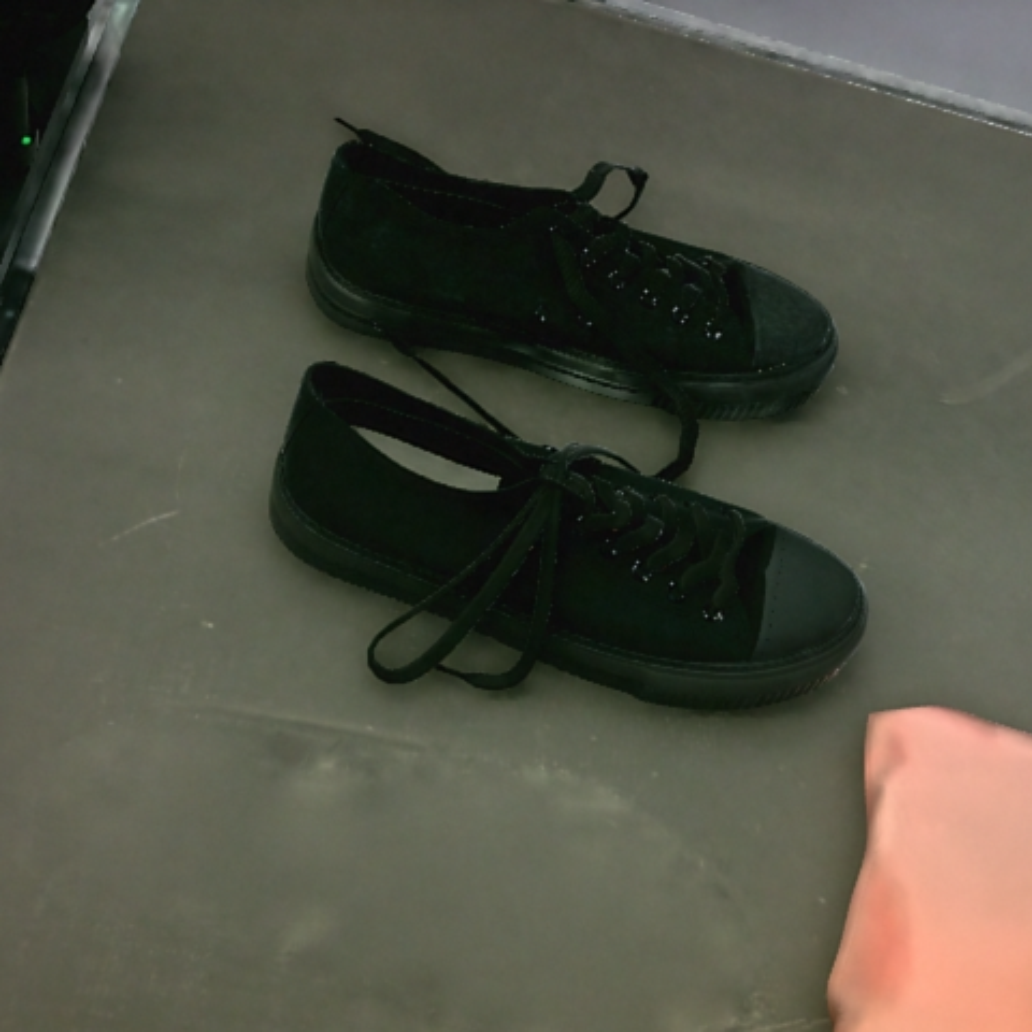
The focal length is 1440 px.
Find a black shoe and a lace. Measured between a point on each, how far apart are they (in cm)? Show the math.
Black shoe: pixel (407, 274), depth ≈ 61.7 cm
Lace: pixel (562, 250), depth ≈ 63.4 cm
Difference in the image plane ≈ 6.6 cm
Depth difference = 63.4 - 61.7 = 1.7 cm
Total distance = sqrt(difference in the image plane^2 + depth difference^2) = sqrt(6.6^2 + 1.7^2) = 6.8 cm
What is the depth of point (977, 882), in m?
0.575
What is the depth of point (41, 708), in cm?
51.4
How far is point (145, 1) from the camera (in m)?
0.725
